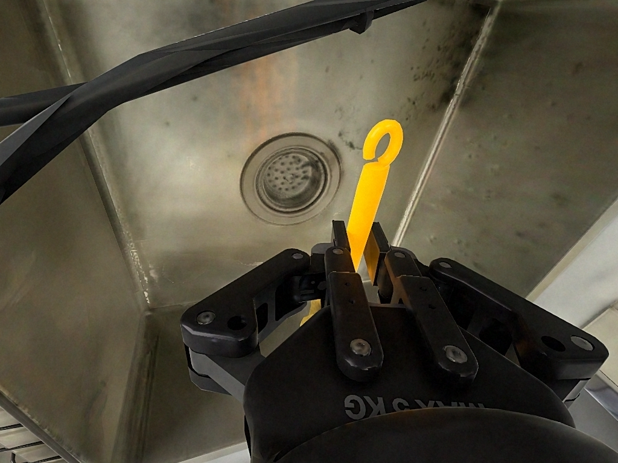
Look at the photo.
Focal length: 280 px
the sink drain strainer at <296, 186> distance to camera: 340 mm.
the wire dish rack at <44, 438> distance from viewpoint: 163 mm.
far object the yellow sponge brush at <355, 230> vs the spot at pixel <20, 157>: The yellow sponge brush at <355, 230>.
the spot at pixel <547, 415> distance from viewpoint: 67 mm.
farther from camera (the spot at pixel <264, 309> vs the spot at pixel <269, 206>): The spot at pixel <269, 206>.
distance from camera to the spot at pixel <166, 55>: 52 mm.
